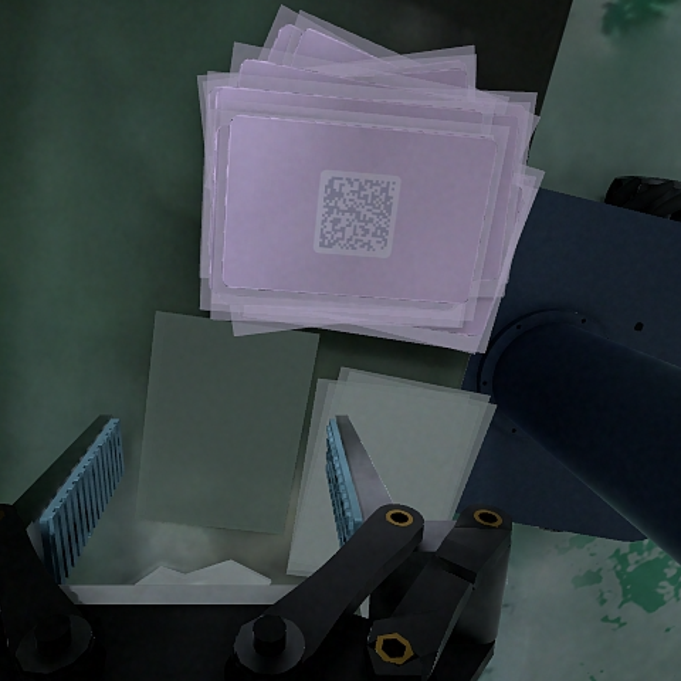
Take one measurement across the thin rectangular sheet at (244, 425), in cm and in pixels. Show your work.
Actual size ≈ 6.4 cm
Endpoints: (144, 414), (301, 432)
Size in pixels = √((301 - 144)² + (432 - 414)²) = 158 px
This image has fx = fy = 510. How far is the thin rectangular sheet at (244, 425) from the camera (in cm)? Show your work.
Distance = focal length × actual size / size in pixels = 510 × 6.4 / 158 = 20.7 cm
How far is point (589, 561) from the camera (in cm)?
115.8
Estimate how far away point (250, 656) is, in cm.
8.1
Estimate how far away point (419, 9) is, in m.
0.172
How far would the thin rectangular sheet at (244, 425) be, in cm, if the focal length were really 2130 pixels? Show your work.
Distance = focal length × actual size / size in pixels = 2130 × 6.4 / 158 = 86.3 cm
